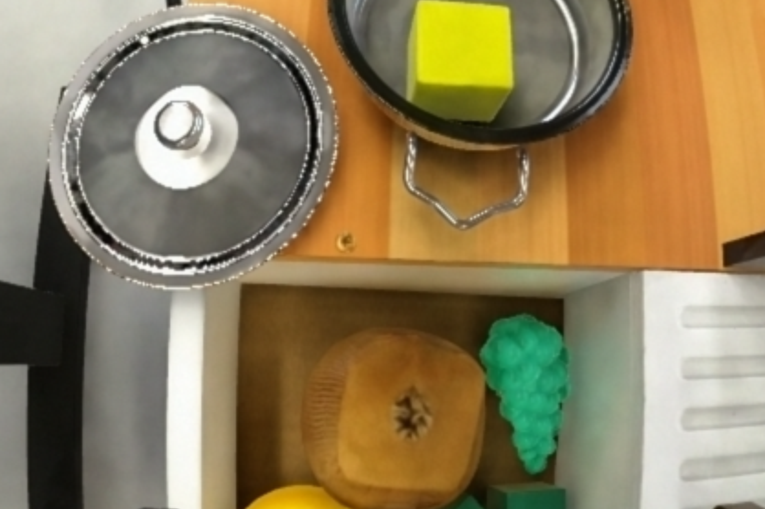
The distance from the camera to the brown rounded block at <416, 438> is 23.5 centimetres.
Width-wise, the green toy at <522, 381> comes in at 3.4 centimetres.
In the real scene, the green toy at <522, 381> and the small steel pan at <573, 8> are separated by 15.5 centimetres, point to point.
